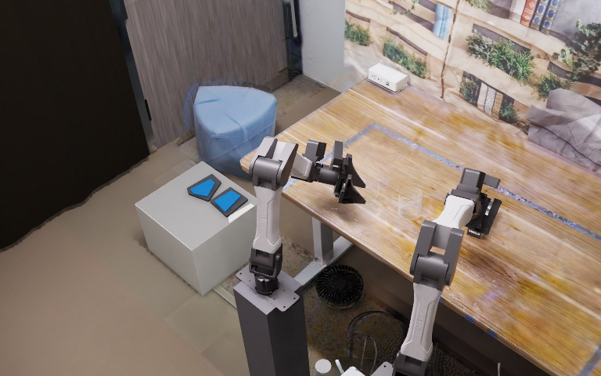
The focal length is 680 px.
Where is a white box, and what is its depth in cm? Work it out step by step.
Location: (386, 73)
Edges: (369, 68), (405, 85)
Size in pixels = √((405 - 369)² + (85 - 68)²) = 40 px
Physical size ≈ 15.4 cm
Distance = focal length · physical size / size in pixels = 680 · 15.4 / 40 = 261.8 cm
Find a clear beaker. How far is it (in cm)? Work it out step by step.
Location: (409, 196)
Edges: (410, 182), (410, 220)
Size in pixels = 220 - 182 = 38 px
Physical size ≈ 11.4 cm
Distance = focal length · physical size / size in pixels = 680 · 11.4 / 38 = 204.0 cm
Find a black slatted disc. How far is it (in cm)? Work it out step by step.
Location: (335, 296)
Edges: (323, 303), (357, 270)
Size in pixels = √((357 - 323)² + (303 - 270)²) = 47 px
Physical size ≈ 21.4 cm
Distance = focal length · physical size / size in pixels = 680 · 21.4 / 47 = 309.6 cm
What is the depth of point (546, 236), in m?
1.99
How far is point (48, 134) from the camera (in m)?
3.14
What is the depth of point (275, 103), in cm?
338.5
